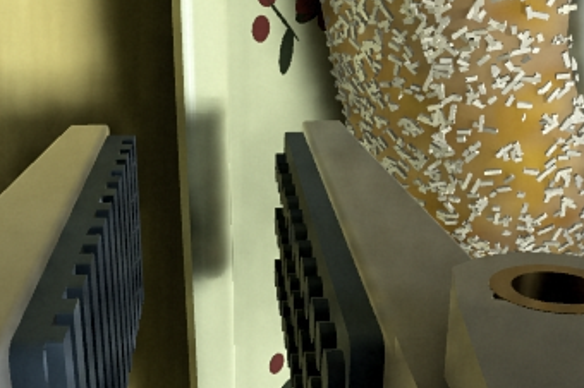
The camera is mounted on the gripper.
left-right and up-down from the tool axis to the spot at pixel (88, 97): 1.4 cm left / 1.1 cm up
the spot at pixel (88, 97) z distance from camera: 11.2 cm
